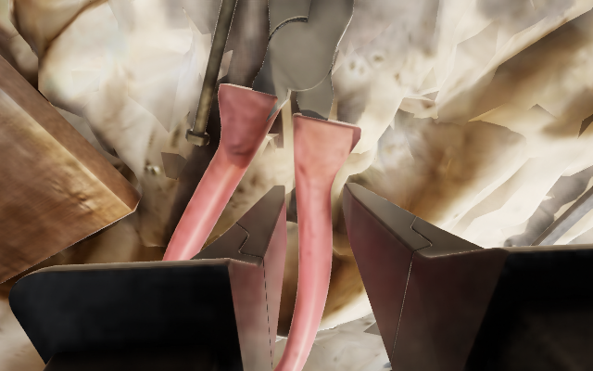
> How far does the hand have to reach forward to get level with the thin metal rod?
1.1 centimetres
> How far does the hand have to reach forward to get level with the spot at pixel (582, 225)?
1.1 centimetres
> How far does the hand have to reach forward to get level with the spot at pixel (501, 188)?
0.9 centimetres
> How far does the hand have to reach forward to get level with the spot at pixel (569, 87)?
1.1 centimetres
> Looking at the image, is the thin metal rod situated on the gripper's left or right?
Options: left | right
left
> For the next grasp on the spot at pixel (501, 188), shift left or shift right?
Options: right | left
right
> How far should you strafe to line up with the spot at pixel (569, 87)?
Options: 9.2 centimetres left | 9.2 centimetres right
9.2 centimetres right
